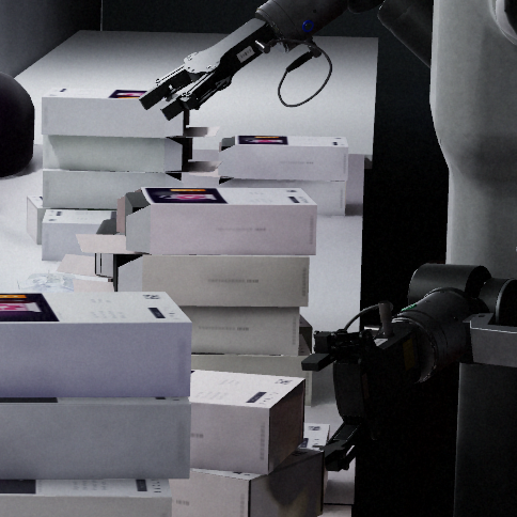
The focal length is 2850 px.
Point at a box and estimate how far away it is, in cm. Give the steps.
Position in the image: (63, 429)
Edge pixels: (38, 479), (40, 397)
Size in the image = √((40 − 38)² + (479 − 397)²) = 82 px
True size ≈ 5.3 cm
Depth = focal length × true size / size in the image = 2850 × 5.3 / 82 = 184.2 cm
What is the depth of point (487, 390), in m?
2.556
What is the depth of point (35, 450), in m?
1.830
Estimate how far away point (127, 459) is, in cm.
183.6
